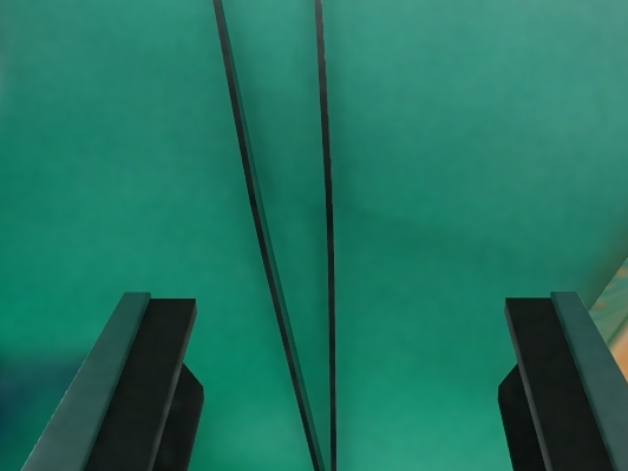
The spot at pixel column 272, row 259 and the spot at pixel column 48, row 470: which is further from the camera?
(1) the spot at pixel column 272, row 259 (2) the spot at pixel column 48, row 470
(1) the spot at pixel column 272, row 259
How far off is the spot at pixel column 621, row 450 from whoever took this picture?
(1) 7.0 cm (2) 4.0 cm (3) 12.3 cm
(3) 12.3 cm
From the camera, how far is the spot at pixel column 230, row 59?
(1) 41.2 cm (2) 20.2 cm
(2) 20.2 cm
